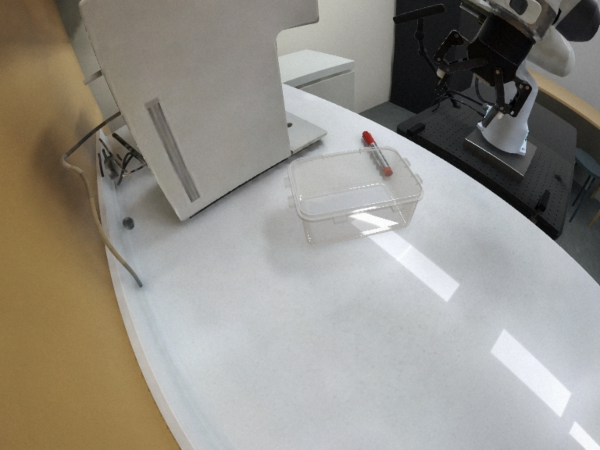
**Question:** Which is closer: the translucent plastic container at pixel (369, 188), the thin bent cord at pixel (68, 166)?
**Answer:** the thin bent cord

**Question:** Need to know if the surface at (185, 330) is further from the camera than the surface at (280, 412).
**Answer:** yep

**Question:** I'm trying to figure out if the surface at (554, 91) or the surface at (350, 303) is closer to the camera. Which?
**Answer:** the surface at (350, 303)

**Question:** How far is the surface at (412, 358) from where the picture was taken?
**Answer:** 269 mm

